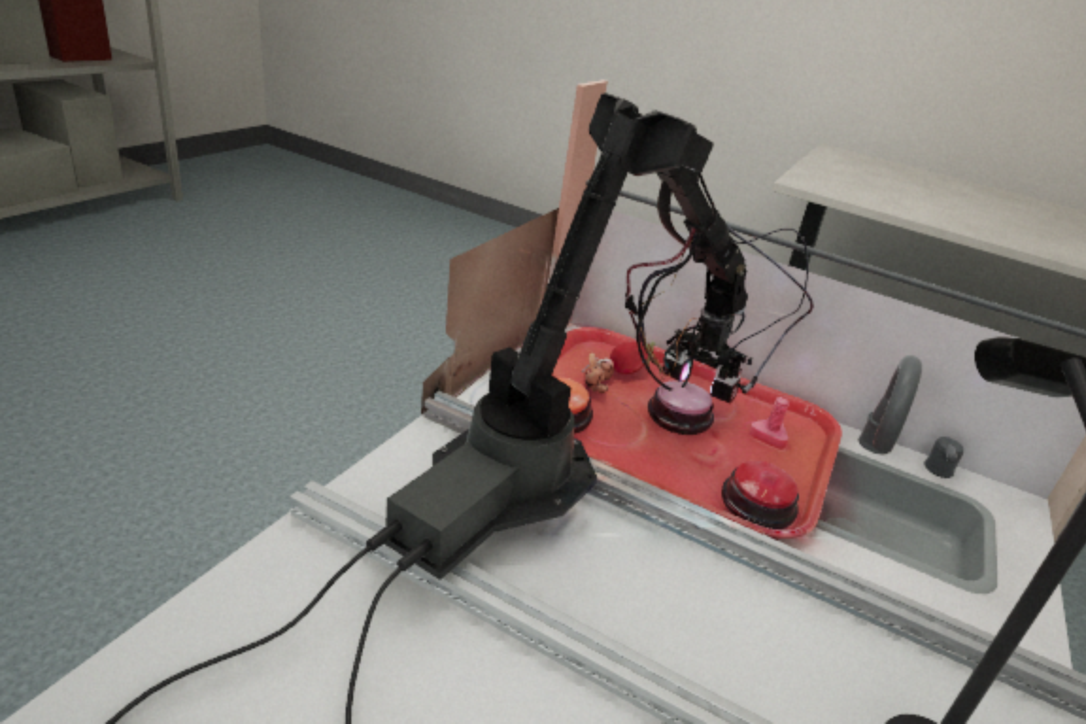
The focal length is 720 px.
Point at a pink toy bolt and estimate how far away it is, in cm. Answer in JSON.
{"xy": [769, 435], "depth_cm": 92.1}
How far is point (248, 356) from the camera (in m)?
2.203
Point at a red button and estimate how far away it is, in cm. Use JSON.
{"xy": [754, 501], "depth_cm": 78.0}
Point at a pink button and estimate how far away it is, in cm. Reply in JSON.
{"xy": [690, 405], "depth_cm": 90.7}
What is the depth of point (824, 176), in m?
2.266
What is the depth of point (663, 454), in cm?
87.2
